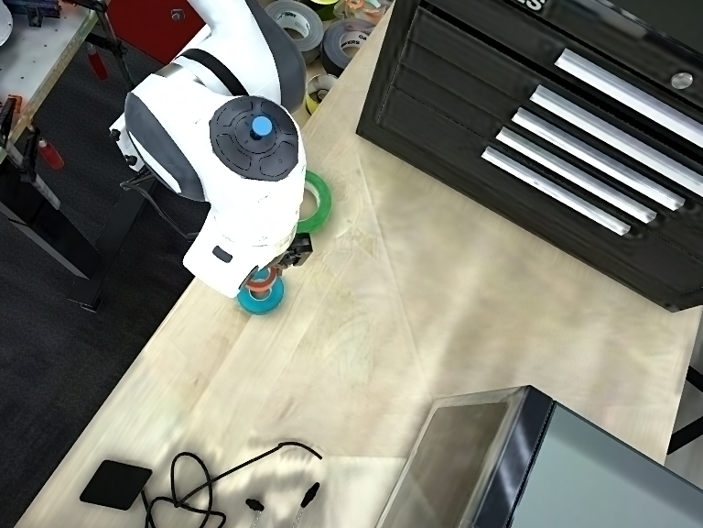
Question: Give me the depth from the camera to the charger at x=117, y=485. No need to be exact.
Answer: 25 inches

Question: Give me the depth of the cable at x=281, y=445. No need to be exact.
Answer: 27 inches

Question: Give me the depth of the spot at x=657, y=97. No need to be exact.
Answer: 21 inches

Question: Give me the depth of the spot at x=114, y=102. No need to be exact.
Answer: 70 inches

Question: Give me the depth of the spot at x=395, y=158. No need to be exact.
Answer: 35 inches

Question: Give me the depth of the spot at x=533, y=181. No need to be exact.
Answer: 29 inches

